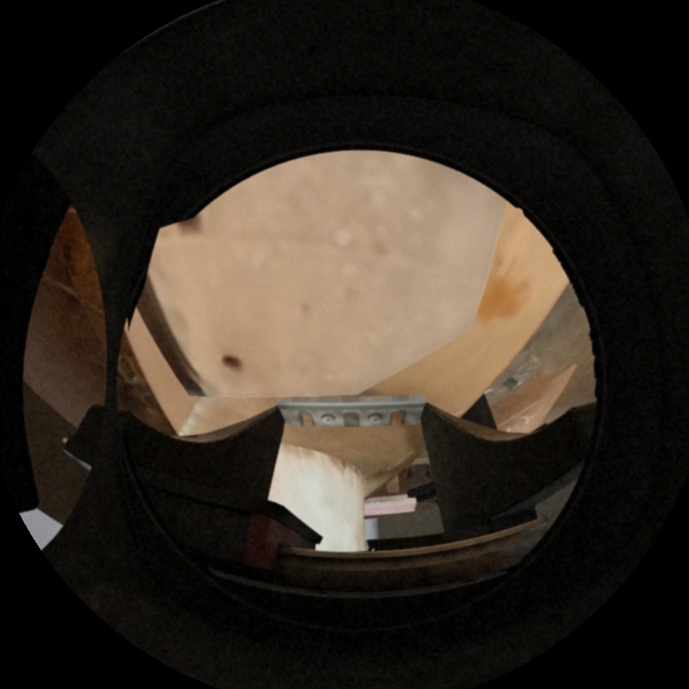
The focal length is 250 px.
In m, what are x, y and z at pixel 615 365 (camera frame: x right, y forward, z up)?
(0.017, 0.009, -0.001)

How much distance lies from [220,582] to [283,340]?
6.0 centimetres

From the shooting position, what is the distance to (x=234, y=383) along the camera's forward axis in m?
0.079

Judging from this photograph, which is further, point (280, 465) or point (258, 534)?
point (280, 465)

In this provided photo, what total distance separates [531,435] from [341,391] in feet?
0.188

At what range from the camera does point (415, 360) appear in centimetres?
7.0

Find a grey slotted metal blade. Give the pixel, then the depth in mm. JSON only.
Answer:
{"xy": [328, 408], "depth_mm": 141}

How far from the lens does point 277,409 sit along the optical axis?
0.457ft

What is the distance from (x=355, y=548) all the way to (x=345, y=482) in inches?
2.40

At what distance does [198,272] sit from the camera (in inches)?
2.04

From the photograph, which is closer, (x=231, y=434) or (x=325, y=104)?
(x=325, y=104)

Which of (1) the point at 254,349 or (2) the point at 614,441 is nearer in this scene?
(2) the point at 614,441

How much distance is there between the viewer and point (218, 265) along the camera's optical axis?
2.00 inches

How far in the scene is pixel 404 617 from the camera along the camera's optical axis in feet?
0.051

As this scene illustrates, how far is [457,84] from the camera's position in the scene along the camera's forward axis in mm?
12

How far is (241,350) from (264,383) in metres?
0.015

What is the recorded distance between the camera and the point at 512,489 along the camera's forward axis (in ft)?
0.164

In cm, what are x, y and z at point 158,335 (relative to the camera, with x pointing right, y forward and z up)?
(-5.9, 6.5, 0.3)
